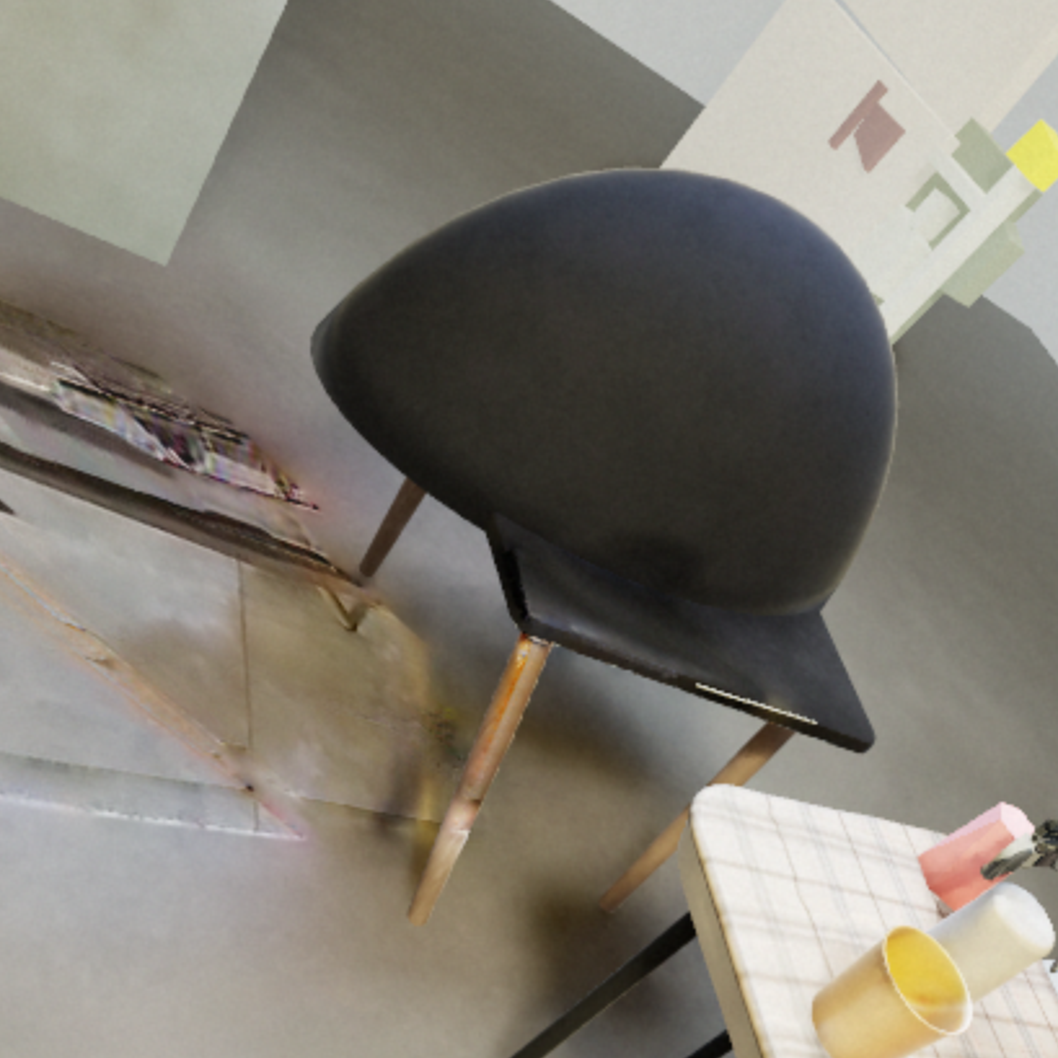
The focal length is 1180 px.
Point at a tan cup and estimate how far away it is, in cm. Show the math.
Pixel: (867, 1007)
Edges: (825, 1047), (953, 962)
Span in pixels = sqrt((953 - 825)^2 + (1047 - 962)^2) = 154 px
Actual span ≈ 11.8 cm
Distance from the camera = focal length * actual span / span in pixels = 1180 * 11.8 / 154 = 90.4 cm
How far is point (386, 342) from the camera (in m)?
1.163
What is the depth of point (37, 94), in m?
1.640
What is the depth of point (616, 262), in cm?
113.2
